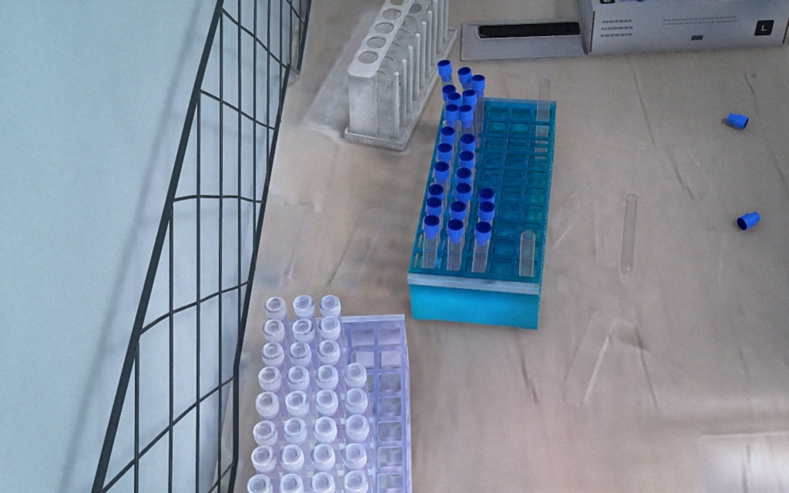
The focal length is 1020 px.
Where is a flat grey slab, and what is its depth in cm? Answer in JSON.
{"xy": [497, 45], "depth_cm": 119.1}
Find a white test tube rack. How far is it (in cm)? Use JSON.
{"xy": [370, 122], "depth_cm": 107.4}
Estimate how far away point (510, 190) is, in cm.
98.3
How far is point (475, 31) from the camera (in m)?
1.211
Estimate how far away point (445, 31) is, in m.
1.184
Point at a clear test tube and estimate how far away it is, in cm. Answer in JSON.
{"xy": [542, 115], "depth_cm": 100.4}
